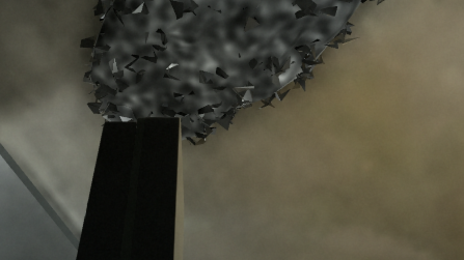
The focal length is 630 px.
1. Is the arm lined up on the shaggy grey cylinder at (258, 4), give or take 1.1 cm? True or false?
false
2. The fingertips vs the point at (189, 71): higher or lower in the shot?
lower
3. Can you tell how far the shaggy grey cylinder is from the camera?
roughly 15.7 cm
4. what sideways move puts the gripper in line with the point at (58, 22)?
left by 3.3 cm
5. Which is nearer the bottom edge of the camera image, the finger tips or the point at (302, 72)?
the finger tips
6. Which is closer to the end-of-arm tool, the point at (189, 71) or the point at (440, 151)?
the point at (189, 71)
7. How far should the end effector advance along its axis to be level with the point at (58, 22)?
roughly 8.8 cm
